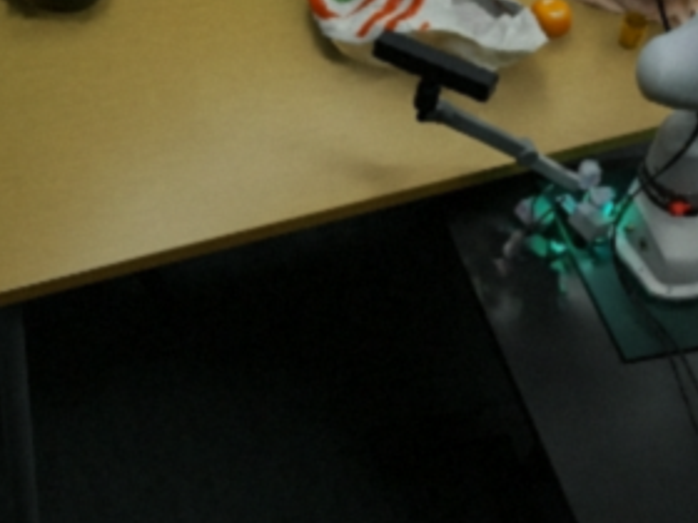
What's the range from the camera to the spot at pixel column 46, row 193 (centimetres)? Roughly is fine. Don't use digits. one hundred ninety-seven centimetres
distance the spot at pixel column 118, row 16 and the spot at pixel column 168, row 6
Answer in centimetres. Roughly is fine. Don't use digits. nine centimetres
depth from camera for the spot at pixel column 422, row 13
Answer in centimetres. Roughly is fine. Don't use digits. two hundred seventeen centimetres
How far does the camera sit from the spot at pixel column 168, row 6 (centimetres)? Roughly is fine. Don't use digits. two hundred twenty-six centimetres
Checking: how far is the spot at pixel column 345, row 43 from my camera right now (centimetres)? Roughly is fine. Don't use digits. two hundred nineteen centimetres
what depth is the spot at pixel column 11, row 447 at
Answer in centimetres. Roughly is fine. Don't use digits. two hundred twenty-four centimetres
